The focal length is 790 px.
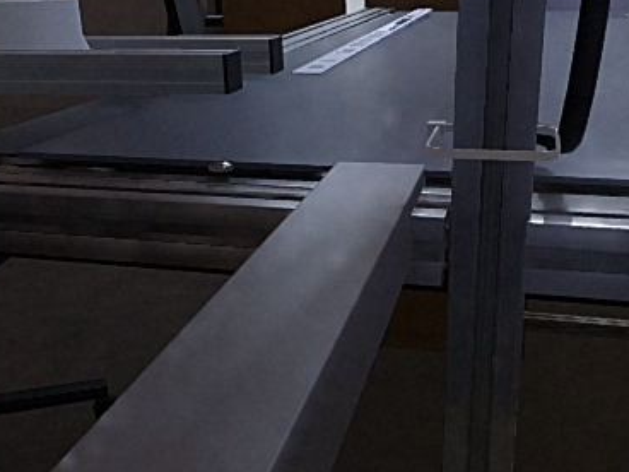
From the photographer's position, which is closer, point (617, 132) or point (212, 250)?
point (212, 250)

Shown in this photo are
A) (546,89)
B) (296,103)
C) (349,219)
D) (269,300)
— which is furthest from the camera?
(546,89)

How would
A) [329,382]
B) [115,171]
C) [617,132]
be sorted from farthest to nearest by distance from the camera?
[617,132]
[115,171]
[329,382]

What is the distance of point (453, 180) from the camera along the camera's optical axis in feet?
0.976

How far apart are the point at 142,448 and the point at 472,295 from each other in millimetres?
187

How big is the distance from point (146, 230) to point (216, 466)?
0.217m

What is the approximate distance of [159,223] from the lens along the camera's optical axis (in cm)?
33.6

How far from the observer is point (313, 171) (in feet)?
1.216

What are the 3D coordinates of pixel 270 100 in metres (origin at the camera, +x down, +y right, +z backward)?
(-0.089, -0.028, -0.523)

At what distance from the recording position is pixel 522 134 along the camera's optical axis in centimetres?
28.5

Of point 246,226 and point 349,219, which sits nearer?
point 349,219

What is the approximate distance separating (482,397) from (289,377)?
0.182 metres

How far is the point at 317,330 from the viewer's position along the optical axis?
19.4 centimetres

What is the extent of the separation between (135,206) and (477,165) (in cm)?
14.3

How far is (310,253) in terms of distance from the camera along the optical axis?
0.245 m

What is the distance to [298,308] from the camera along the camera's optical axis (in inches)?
8.15

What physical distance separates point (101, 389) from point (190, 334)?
54.98 inches

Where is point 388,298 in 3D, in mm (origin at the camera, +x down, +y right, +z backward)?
(21, 25, -262)

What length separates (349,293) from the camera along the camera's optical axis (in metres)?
0.215

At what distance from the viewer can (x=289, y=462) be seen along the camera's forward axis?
0.497ft

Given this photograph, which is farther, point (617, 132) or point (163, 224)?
point (617, 132)

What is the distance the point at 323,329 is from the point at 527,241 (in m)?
0.129

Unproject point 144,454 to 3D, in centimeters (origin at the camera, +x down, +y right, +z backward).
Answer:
(4.0, -3.2, -14.8)
